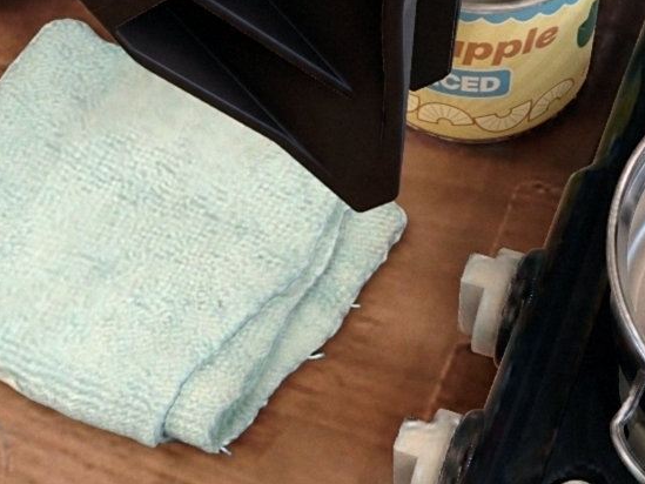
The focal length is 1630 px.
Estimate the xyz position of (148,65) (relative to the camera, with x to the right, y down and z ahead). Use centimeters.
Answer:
(-3.5, -3.6, 32.9)

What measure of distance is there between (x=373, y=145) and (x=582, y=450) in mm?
80

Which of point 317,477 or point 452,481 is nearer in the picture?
point 452,481

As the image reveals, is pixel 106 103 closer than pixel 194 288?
No

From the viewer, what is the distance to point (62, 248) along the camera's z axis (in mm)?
434

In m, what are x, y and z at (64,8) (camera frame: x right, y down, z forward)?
(-0.078, -0.071, 0.494)

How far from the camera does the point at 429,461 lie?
1.202 ft

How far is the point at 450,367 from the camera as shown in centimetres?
42.2

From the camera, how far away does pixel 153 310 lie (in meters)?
0.423

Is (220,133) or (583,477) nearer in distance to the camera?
(583,477)

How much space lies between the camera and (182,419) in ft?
1.332

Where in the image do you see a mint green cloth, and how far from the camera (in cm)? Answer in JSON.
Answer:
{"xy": [46, 276], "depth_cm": 42.9}

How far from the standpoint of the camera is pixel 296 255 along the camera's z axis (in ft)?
1.418

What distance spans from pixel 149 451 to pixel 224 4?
0.457 feet

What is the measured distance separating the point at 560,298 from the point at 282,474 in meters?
0.083

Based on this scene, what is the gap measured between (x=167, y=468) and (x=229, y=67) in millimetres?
115

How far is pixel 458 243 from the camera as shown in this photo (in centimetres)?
44.3

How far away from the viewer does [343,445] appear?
41.0 cm
